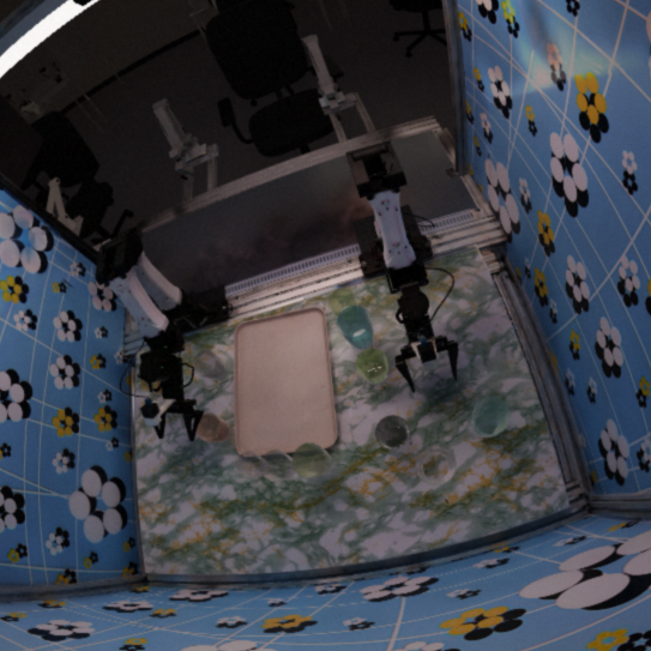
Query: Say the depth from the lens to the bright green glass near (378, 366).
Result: 95.6 centimeters
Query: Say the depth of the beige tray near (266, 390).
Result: 101.7 centimeters
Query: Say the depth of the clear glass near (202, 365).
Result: 105.4 centimeters
